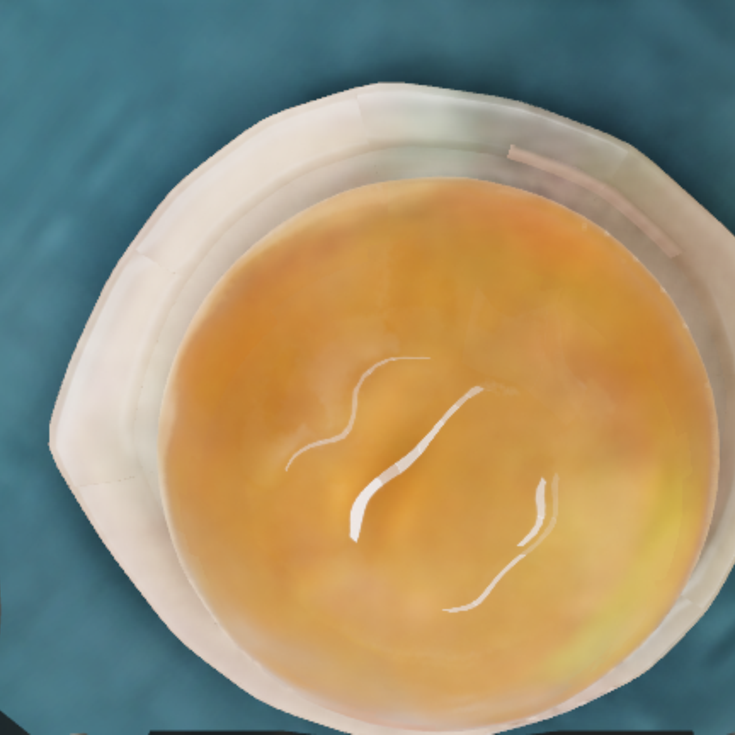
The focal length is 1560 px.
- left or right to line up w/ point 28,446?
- left
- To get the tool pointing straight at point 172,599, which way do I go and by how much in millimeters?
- 38 millimeters to the left and 31 millimeters down
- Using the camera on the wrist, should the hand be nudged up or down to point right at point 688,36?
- up
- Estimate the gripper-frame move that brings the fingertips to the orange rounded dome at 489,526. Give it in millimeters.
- 5 millimeters to the right, 8 millimeters down and 20 millimeters forward
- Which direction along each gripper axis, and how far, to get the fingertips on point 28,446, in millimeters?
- 60 millimeters to the left, 12 millimeters down and 65 millimeters forward
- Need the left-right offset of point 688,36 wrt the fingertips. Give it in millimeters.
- 32 millimeters to the right
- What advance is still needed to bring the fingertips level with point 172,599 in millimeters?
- 55 millimeters
